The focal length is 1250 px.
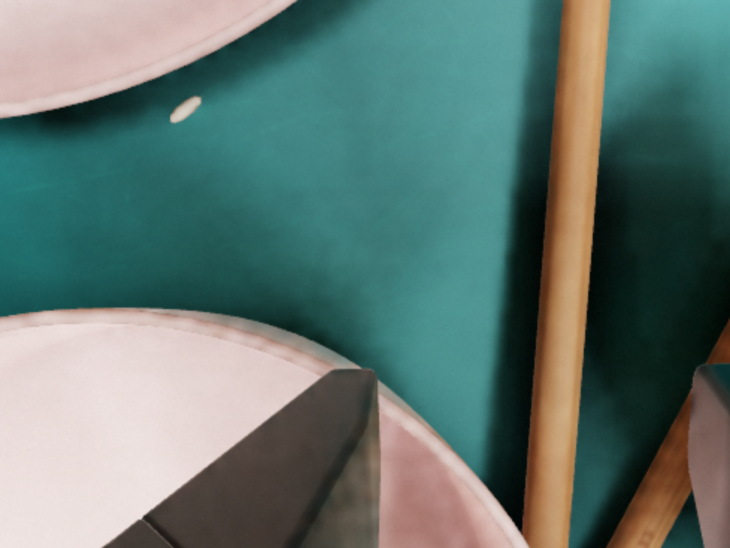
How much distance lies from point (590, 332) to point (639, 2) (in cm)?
5.1

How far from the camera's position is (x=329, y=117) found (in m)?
0.19

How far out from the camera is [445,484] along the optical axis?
195 mm

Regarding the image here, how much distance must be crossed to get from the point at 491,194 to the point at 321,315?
0.108ft

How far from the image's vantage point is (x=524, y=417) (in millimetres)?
198

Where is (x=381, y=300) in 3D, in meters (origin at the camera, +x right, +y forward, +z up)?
(0.003, 0.196, -0.004)

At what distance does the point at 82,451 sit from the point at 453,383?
6.0 cm

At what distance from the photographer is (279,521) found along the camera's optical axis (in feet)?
0.25

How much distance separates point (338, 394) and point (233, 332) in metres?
0.05

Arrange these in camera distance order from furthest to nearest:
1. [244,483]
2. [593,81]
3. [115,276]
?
1. [115,276]
2. [593,81]
3. [244,483]

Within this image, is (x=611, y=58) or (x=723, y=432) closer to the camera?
(x=723, y=432)

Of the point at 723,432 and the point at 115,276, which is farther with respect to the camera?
the point at 115,276

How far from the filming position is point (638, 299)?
0.19 metres

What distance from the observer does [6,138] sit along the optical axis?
195 mm

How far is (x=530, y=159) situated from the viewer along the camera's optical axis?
19.0 centimetres

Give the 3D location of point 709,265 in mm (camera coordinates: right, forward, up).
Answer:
(54, 191, 1)

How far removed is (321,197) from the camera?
0.19m

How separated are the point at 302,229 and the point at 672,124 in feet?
0.19

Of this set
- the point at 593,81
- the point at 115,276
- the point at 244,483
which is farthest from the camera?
the point at 115,276

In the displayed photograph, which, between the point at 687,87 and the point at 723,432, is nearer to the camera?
the point at 723,432

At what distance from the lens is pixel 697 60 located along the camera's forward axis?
0.18 m

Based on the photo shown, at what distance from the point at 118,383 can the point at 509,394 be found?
0.203ft

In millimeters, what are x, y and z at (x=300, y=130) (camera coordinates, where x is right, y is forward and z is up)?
(-10, 192, 22)
